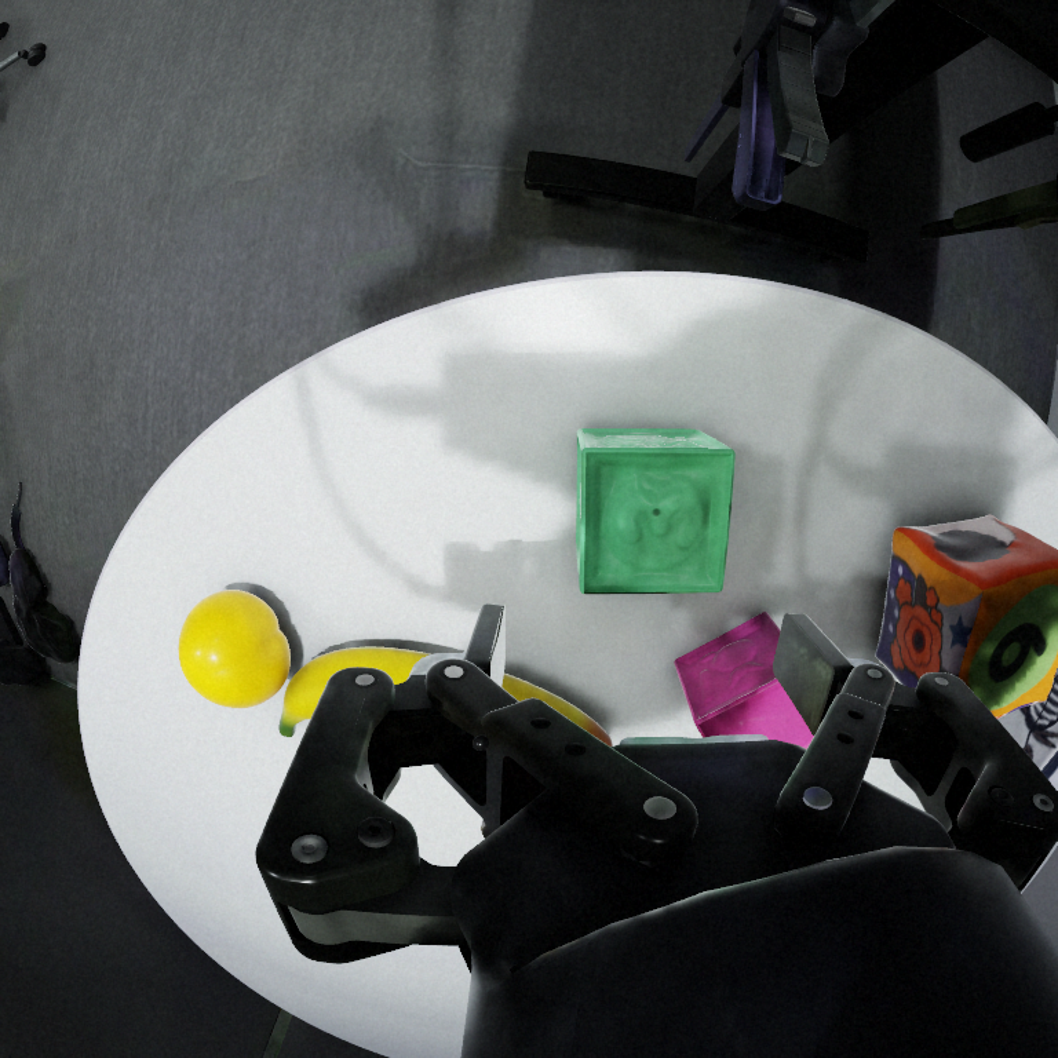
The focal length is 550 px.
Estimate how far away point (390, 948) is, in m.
0.068
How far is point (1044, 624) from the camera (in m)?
0.164
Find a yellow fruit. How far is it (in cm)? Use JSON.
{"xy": [230, 635], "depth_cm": 22.5}
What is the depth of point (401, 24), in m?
0.719
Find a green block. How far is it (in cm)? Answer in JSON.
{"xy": [637, 506], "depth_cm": 18.6}
